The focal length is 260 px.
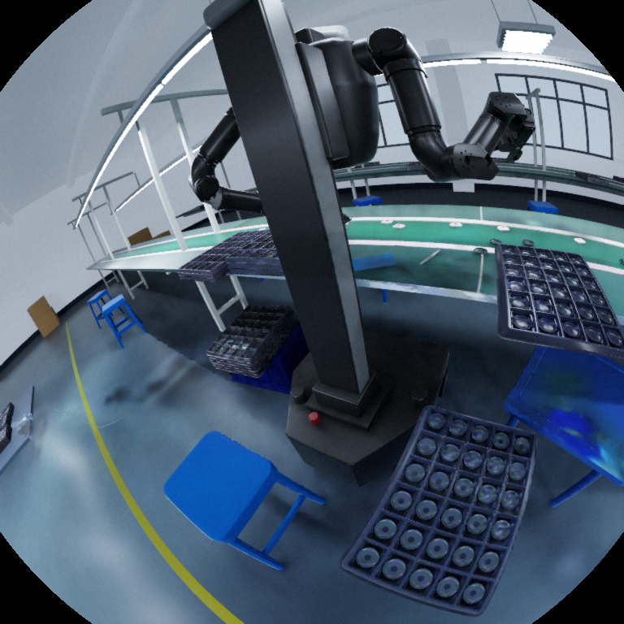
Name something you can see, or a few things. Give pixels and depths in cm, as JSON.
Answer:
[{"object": "black parts tray", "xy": [562, 289], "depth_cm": 42.8}, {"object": "white conveyor rail", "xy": [413, 243], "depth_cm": 81.5}, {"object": "stool", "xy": [210, 483], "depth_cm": 57.4}]

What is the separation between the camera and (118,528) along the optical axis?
2.436ft

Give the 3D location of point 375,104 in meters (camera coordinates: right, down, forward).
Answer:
(0.151, -0.492, 0.475)

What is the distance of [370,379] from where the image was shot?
814 mm

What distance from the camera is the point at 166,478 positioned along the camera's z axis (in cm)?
100.9

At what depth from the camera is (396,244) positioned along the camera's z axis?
0.839 m

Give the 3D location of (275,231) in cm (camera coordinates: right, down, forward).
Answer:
(-8.1, -18.0, 56.8)

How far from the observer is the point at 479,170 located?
405 millimetres

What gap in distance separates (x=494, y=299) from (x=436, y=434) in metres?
0.337

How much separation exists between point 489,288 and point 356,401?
0.492 metres

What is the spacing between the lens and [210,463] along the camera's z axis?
0.630 metres

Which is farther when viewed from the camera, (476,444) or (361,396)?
(361,396)

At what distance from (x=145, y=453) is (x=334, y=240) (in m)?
1.530

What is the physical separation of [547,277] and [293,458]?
114.1 centimetres

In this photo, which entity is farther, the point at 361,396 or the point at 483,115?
the point at 361,396

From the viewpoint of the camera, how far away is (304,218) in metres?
0.505

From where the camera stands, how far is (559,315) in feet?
1.185

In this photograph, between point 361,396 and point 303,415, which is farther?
point 303,415
